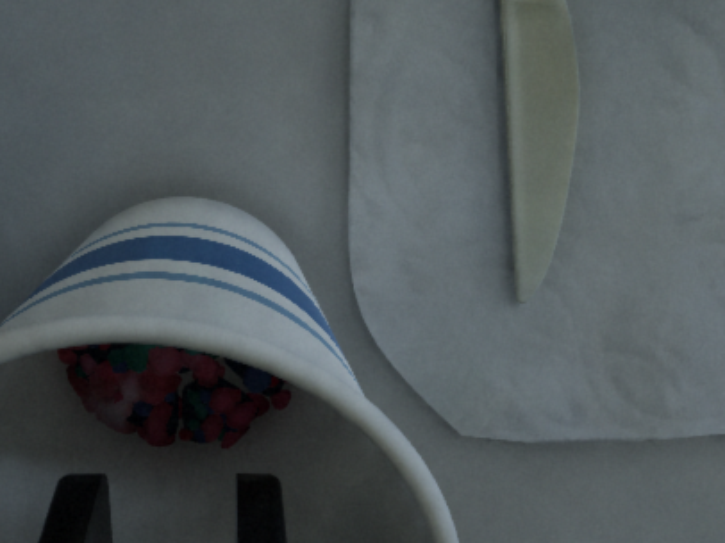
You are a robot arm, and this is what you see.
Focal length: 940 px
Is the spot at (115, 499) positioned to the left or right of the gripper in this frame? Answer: Left.
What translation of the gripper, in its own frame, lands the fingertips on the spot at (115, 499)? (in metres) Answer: 0.017 m left, then 0.029 m down, then 0.052 m forward.
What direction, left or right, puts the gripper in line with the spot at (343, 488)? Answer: Right.
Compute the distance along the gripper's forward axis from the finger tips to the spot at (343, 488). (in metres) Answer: 0.027 m.
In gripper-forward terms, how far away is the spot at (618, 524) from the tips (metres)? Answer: 0.087 m.
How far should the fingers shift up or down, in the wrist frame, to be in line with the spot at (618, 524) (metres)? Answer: 0.058 m down.
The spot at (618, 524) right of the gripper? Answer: Yes.
